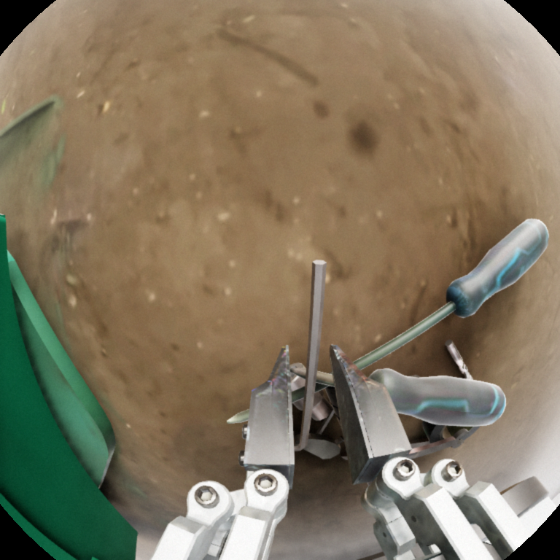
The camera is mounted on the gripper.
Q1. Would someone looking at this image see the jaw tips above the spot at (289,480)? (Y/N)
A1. Y.

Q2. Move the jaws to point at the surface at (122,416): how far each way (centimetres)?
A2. Shift it 14.7 centimeters left and 9.8 centimeters down.

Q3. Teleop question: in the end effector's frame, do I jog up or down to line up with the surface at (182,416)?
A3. For pointing at the surface at (182,416), the required vertical shift in gripper coordinates is down.

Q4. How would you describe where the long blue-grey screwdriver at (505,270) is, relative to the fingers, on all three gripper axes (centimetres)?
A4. 12.3 centimeters right, 3.5 centimeters up and 1.2 centimeters forward, relative to the hand.

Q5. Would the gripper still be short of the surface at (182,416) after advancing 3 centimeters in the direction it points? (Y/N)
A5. N

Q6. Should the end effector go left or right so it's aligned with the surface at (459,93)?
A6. Going by the photo, right.

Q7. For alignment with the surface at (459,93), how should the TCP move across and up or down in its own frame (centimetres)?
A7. To center the surface at (459,93) on the tool axis, the gripper moves 11.8 centimeters right and 15.3 centimeters up.

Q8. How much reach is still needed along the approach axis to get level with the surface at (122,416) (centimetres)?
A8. Around 1.4 centimeters to go.

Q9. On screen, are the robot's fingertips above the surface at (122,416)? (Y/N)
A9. Y.

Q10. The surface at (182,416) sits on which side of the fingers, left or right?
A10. Should be left.

